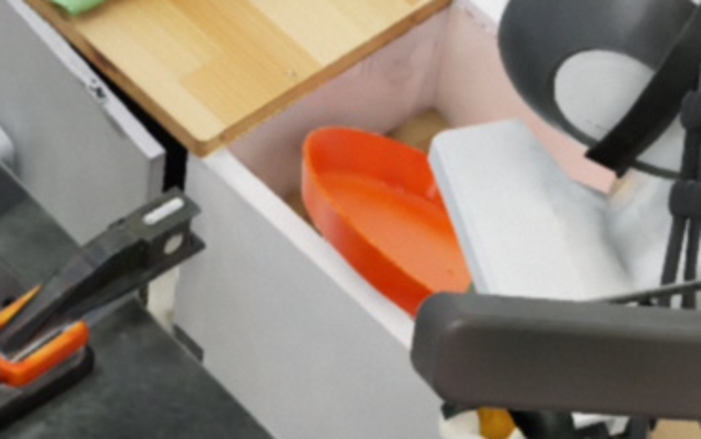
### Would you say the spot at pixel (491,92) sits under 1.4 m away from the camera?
No

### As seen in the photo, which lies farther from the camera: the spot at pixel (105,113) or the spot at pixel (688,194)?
The spot at pixel (105,113)

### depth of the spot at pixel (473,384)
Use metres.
~1.18 m

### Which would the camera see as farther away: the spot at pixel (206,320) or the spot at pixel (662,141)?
The spot at pixel (206,320)

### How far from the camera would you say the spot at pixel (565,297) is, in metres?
~1.43 m

